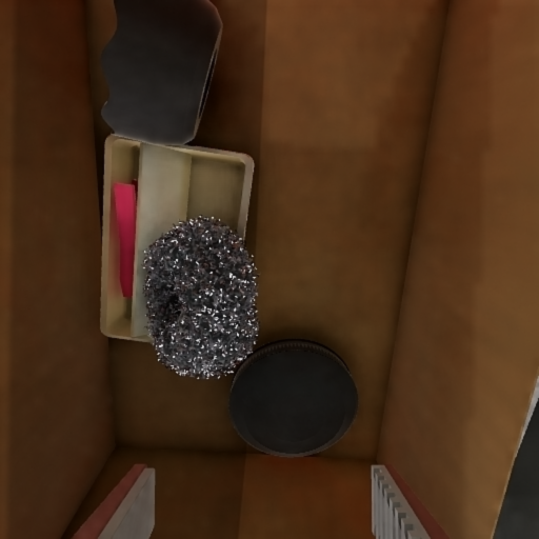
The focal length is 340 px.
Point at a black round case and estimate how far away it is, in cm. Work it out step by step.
Pixel: (292, 399)
Endpoints: (229, 397), (357, 397)
Apparent size = 357 − 229 = 128 px
Actual size ≈ 7.3 cm
Distance from the camera = focal length × actual size ÷ apparent size = 340 × 7.3 ÷ 128 = 19.4 cm
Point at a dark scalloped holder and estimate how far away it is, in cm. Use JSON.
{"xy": [161, 80], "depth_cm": 12.5}
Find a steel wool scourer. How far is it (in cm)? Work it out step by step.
Pixel: (183, 294)
Endpoints: (199, 215), (204, 378)
Apparent size = √((204 − 199)² + (378 − 215)²) = 163 px
Actual size ≈ 7.5 cm
Distance from the camera = focal length × actual size ÷ apparent size = 340 × 7.5 ÷ 163 = 15.6 cm
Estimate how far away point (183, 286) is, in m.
0.145
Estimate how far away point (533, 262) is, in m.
0.107
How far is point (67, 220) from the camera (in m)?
0.165
